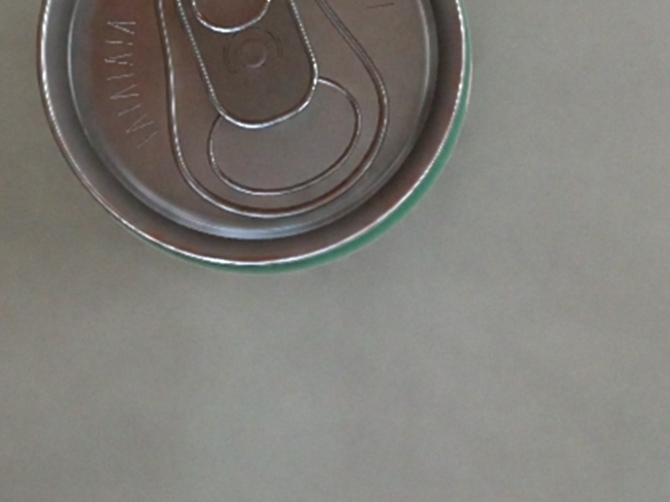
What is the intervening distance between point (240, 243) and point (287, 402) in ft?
0.344

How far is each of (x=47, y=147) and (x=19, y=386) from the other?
0.155 ft

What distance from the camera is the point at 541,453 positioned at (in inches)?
11.19

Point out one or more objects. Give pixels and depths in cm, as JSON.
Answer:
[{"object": "can", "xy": [297, 112], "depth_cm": 18.2}]

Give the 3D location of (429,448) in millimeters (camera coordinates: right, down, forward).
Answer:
(19, 39, 285)

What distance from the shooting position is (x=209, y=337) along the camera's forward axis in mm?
285

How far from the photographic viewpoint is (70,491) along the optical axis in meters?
0.286

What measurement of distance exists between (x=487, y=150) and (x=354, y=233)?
0.356 ft

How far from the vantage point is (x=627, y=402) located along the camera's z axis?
284 millimetres

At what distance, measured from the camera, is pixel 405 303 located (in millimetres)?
284

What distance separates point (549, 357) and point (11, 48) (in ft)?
0.400

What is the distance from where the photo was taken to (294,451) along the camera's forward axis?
28.5 cm

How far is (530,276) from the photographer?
283mm

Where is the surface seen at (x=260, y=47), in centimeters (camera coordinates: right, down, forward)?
(-0.9, -2.6, 18.1)

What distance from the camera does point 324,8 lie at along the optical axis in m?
0.182
